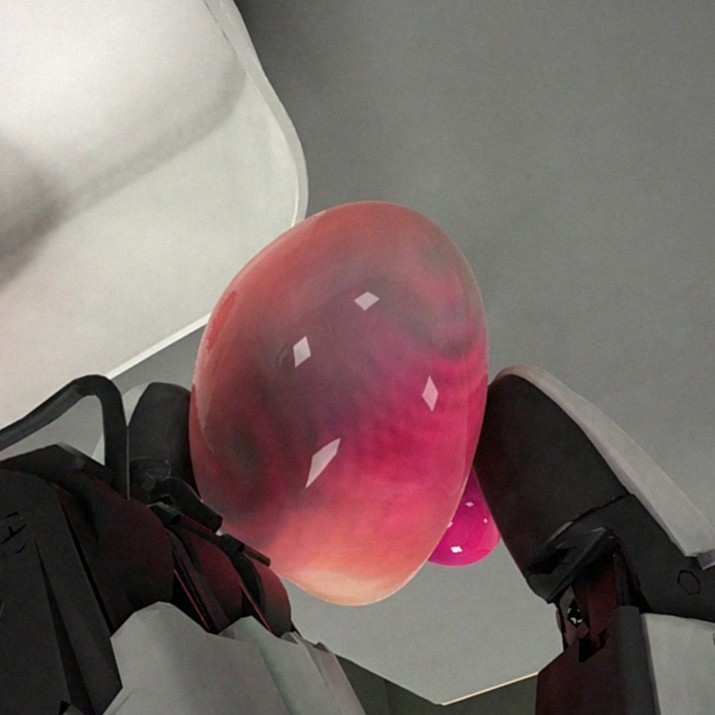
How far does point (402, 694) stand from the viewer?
4.347 feet

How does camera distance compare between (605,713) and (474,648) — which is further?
(474,648)

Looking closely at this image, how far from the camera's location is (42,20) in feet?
0.699

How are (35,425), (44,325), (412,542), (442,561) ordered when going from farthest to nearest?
(442,561) > (44,325) > (412,542) > (35,425)

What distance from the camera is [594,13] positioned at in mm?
245

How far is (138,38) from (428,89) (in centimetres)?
11.1

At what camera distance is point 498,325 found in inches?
14.29

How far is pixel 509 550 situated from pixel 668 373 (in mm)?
365

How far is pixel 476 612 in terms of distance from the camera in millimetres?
698

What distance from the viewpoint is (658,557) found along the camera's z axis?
0.095 m

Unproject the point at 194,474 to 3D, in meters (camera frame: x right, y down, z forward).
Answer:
(-0.033, 0.023, 0.123)

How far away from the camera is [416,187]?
287 millimetres

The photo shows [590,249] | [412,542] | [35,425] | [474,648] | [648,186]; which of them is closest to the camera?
[35,425]

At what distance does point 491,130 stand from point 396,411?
21.4cm

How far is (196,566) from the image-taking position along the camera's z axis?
6.5 centimetres

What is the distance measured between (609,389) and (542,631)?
49.9 centimetres

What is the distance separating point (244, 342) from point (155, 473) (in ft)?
0.082

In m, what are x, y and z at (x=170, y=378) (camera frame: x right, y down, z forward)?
(-0.104, 0.012, 0.346)

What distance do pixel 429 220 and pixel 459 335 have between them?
0.020m

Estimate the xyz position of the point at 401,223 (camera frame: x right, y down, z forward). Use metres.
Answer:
(0.007, -0.021, 0.099)

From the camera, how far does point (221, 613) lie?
62 mm

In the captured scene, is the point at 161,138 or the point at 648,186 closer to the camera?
the point at 161,138

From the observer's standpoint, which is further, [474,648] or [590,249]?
[474,648]
